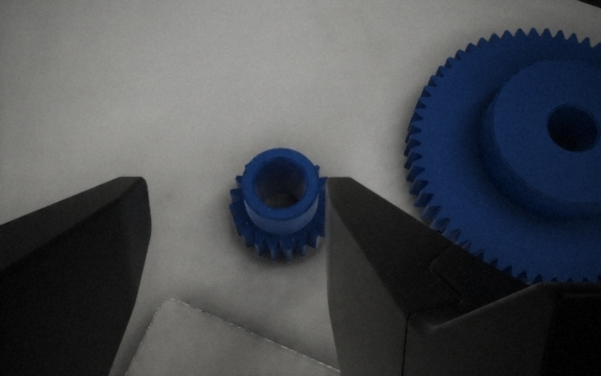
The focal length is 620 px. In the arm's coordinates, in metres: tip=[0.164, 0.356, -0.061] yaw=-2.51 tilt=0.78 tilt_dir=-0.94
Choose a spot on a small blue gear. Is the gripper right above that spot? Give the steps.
Small blue gear: pixel (294, 168)
Where the gripper would land: (252, 257)
Error right in the image ≈ 0.009 m
Error up in the image ≈ 0.014 m
Image right, in the arm's axes = (cos(yaw), sin(yaw)) = (cos(-2.51), sin(-2.51)) = (-0.807, -0.590)
Image up, in the arm's axes = (-sin(yaw), cos(yaw)) = (0.590, -0.807)
Move = error right * image right + error up * image up = 0.009 * (-0.807, -0.590) + 0.014 * (0.590, -0.807) = (0.001, -0.017) m
New position = tip + move = (0.164, 0.356) + (0.001, -0.017) = (0.165, 0.339) m
Length of the move = sqrt(0.001^2 + (-0.017)^2) = 0.017 m
Lined up (within 0.02 m)? 0.017 < 0.02, so yes
